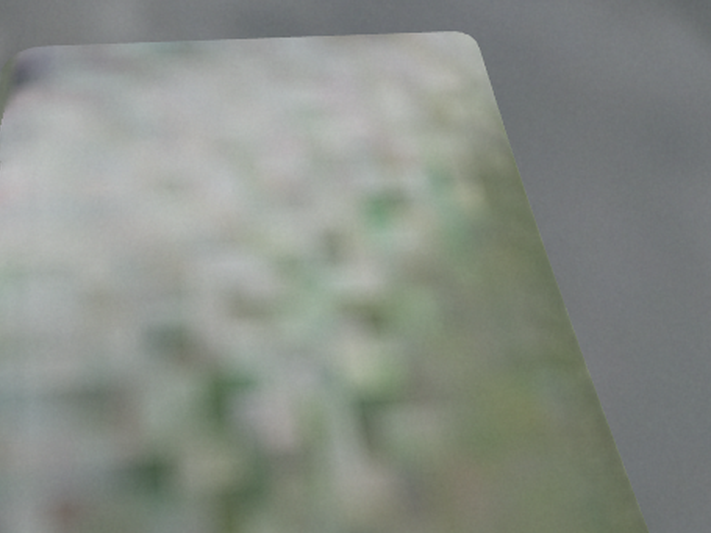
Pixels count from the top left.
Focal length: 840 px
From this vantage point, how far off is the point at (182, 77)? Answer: Roughly 10 cm
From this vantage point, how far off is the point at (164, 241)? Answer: Roughly 9 cm
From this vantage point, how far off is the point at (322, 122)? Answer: Roughly 10 cm
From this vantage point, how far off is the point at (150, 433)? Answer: Roughly 7 cm
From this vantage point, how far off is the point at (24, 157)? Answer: Roughly 9 cm
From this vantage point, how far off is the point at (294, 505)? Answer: Roughly 7 cm
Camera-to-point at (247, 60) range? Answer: Roughly 10 cm
